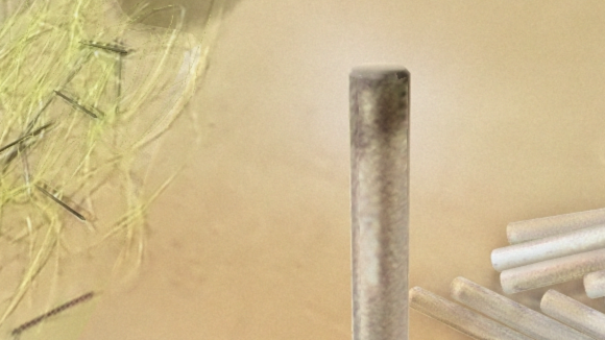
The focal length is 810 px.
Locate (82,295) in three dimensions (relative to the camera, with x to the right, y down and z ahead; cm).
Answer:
(-8.6, 4.9, 33.7)

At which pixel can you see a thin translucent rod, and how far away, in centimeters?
[377,318], 9.4 centimeters

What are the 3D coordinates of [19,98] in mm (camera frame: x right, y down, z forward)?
(-142, -37, 431)

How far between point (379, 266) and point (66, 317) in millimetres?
270

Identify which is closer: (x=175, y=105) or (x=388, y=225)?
(x=388, y=225)

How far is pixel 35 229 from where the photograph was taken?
0.37 m

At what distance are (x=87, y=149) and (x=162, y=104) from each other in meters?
0.04

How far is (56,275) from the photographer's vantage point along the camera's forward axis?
352mm

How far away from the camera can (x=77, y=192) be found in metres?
0.37

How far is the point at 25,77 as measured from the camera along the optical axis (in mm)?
437

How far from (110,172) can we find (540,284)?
0.677ft

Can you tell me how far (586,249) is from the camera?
0.22 meters

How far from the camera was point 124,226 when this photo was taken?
342mm

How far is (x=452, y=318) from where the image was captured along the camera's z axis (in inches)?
9.16

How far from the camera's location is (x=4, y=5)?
0.48m

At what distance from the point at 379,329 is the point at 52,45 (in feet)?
1.24

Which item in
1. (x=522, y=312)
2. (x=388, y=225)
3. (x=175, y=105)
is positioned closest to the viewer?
(x=388, y=225)
